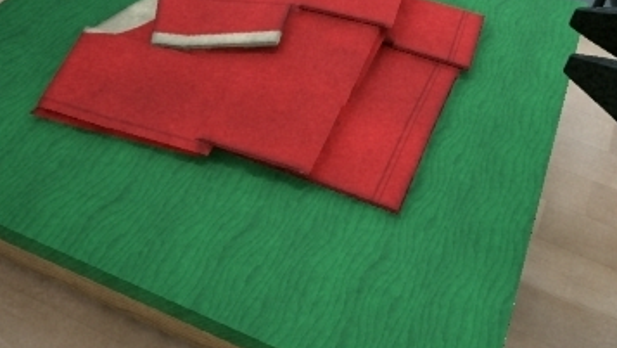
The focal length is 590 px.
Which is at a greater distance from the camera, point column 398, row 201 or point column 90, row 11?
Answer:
point column 90, row 11
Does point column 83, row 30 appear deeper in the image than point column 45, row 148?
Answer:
Yes.
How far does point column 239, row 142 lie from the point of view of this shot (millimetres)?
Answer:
387
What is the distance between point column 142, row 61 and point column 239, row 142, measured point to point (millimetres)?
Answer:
110
